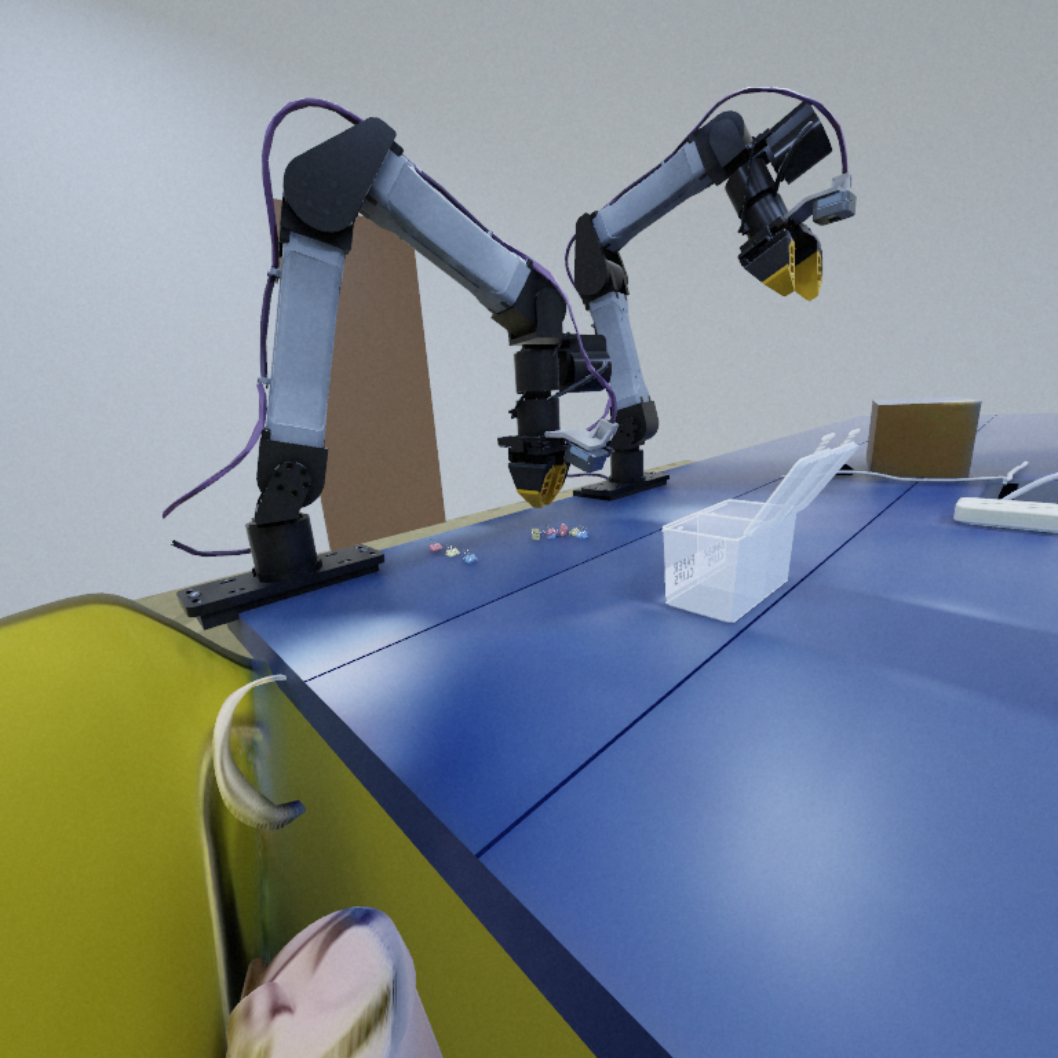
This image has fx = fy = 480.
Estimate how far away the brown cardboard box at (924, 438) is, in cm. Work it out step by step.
Actual size ≈ 14.9 cm
Edge pixels: (924, 398), (924, 476)
Size in the image = 476 - 398 = 78 px
Depth = focal length · actual size / size in the image = 480 · 14.9 / 78 = 91.7 cm
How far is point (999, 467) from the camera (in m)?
0.913
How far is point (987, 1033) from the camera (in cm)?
14.1
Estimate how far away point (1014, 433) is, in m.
1.351
